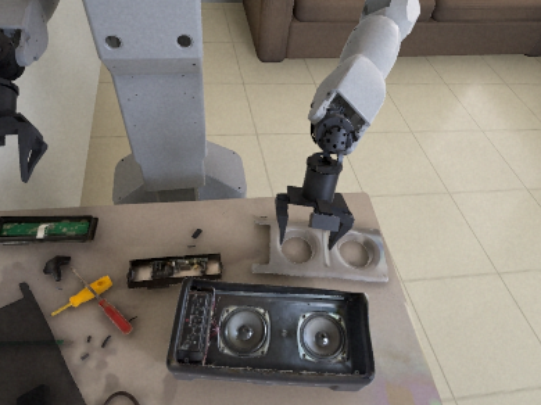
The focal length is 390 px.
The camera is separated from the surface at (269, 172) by 2.00 m.
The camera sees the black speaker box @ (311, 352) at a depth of 0.62 m.
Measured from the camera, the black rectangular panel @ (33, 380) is 0.63 m away.
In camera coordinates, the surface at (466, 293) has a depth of 1.70 m.
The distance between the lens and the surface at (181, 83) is 0.83 m.
